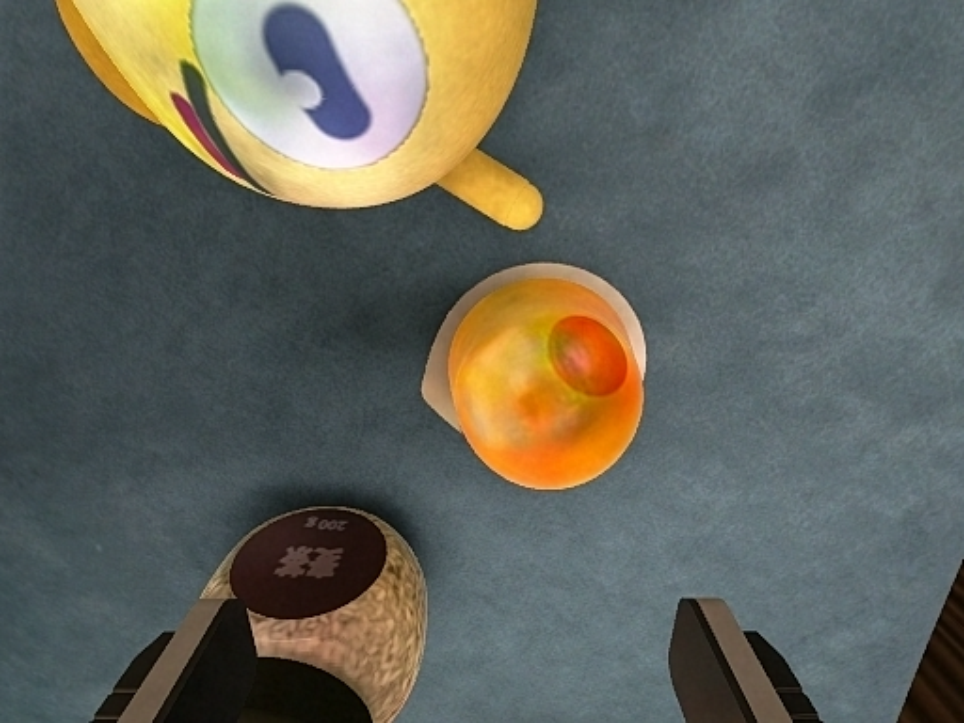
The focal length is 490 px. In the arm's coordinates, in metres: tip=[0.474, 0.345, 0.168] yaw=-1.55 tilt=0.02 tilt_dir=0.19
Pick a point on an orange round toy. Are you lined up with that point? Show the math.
Orange round toy: pixel (543, 347)
Going straight down, the gripper lands at: (471, 431)
Error right in the image: about 0.023 m
Error up in the image: about 0.033 m
Image right, in the arm's axes = (cos(yaw), sin(yaw)) = (cos(-1.55), sin(-1.55)) = (0.021, -1.000)
Image up, in the arm's axes = (-sin(yaw), cos(yaw)) = (1.000, 0.021)
Move = error right * image right + error up * image up = 0.023 * (0.021, -1.000) + 0.033 * (1.000, 0.021) = (0.033, -0.022) m
Goal = tip + move = (0.474, 0.345) + (0.033, -0.022) = (0.507, 0.323) m
Distance to move = sqrt(0.033^2 + (-0.022)^2) = 0.040 m
Lined up (within 0.02 m)? 0.040 >= 0.02, so no
